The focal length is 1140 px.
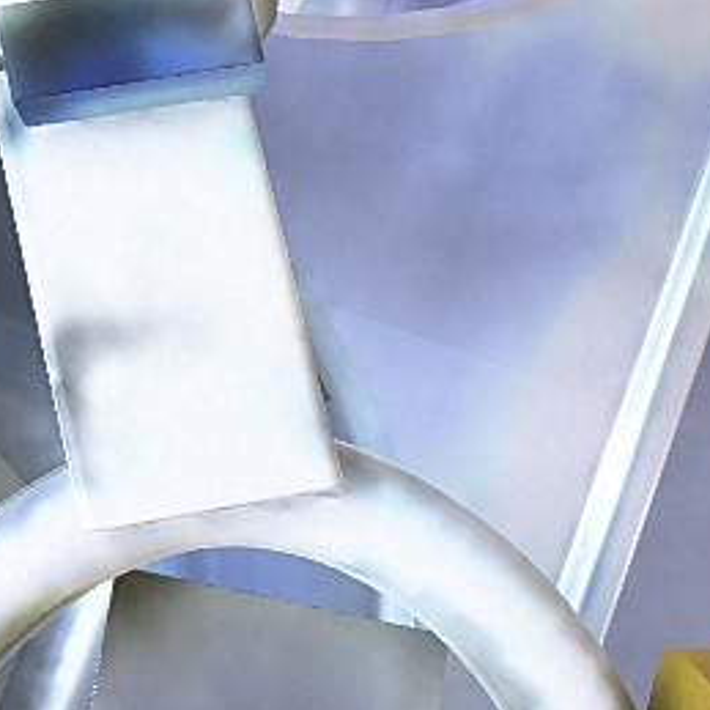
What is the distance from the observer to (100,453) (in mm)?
84

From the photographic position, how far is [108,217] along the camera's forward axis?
3.41 inches

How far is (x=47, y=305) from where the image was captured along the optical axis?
0.09 metres

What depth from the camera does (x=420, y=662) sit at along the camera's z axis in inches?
3.89

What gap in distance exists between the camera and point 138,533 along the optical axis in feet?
0.29

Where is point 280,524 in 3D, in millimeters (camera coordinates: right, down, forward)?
(-6, 13, 90)

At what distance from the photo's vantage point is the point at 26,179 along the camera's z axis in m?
0.09

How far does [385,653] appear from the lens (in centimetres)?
9.9

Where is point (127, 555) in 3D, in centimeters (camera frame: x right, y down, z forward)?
(-1.8, 1.6, 8.9)

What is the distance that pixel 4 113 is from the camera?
0.285ft

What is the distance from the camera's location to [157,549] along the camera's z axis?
89 millimetres

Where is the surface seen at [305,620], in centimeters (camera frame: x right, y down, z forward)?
(-0.5, 2.3, 9.8)
